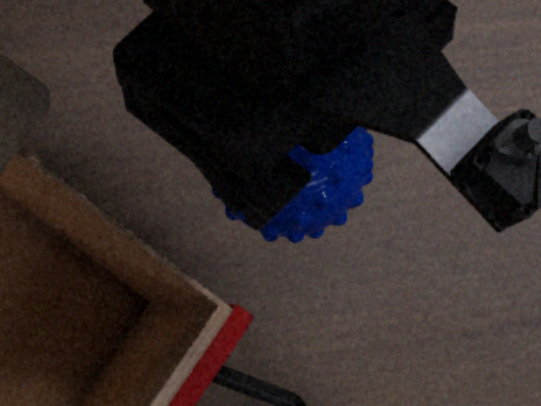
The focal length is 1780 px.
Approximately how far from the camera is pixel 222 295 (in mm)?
767

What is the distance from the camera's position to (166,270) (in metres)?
0.67

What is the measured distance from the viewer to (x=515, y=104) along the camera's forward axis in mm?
805

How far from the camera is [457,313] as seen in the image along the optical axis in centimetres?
78.3

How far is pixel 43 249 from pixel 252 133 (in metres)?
0.21

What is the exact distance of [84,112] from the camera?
771 mm

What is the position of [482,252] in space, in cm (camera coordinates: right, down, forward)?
(9.4, 2.2, 79.0)

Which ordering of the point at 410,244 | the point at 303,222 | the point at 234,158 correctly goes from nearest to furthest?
the point at 234,158 < the point at 303,222 < the point at 410,244

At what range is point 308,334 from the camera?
2.526ft

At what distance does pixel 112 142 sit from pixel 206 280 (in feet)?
0.23

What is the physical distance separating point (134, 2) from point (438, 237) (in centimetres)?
16.8

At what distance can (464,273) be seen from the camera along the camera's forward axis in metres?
0.79

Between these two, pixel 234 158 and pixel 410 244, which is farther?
pixel 410 244

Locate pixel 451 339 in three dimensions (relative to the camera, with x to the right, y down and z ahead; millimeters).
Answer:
(79, 60, 780)

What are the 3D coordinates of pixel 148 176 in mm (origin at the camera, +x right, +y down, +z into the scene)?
(-52, -11, 771)

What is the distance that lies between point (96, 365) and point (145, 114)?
190 mm

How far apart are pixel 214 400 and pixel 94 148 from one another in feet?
0.39

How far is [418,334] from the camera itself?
0.78 m

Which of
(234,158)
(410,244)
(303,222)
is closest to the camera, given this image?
(234,158)

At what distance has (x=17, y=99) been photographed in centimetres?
64.1
